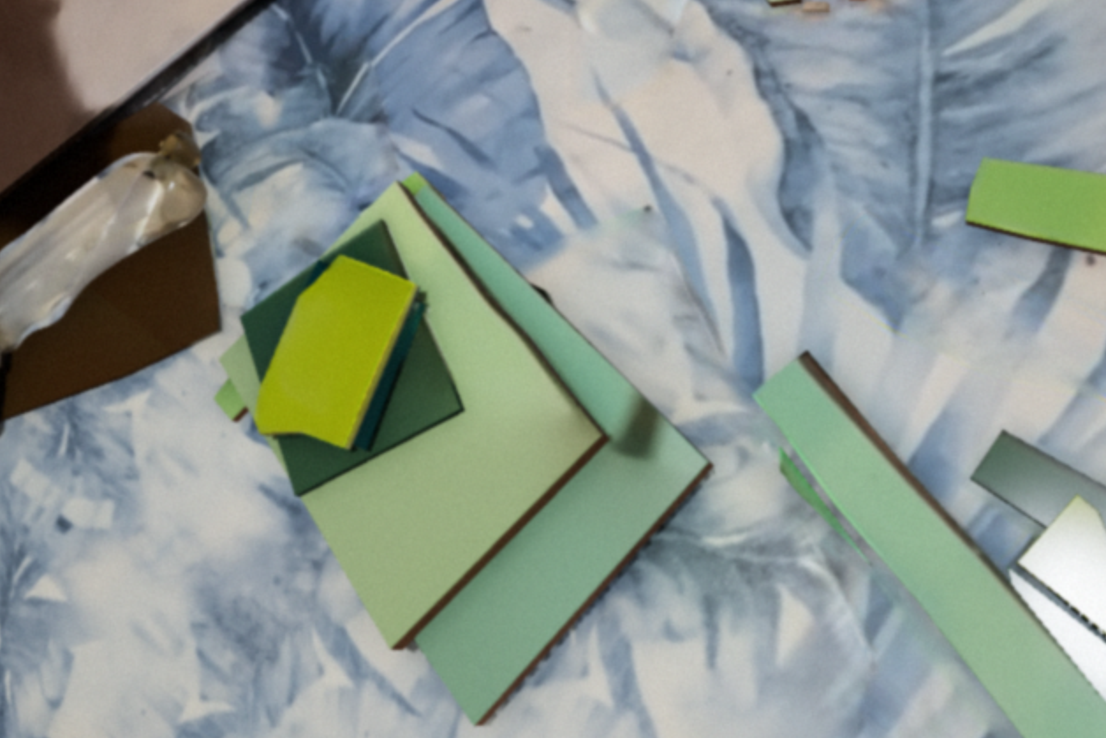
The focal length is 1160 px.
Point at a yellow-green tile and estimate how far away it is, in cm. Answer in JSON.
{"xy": [340, 369], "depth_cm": 40.0}
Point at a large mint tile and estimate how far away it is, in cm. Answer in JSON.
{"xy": [479, 678], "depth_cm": 37.8}
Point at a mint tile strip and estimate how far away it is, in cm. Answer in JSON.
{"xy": [953, 585], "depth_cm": 32.5}
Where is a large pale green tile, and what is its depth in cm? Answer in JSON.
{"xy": [416, 541], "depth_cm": 38.8}
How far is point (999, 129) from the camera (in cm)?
35.2
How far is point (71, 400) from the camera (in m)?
0.50
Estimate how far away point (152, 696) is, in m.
0.45
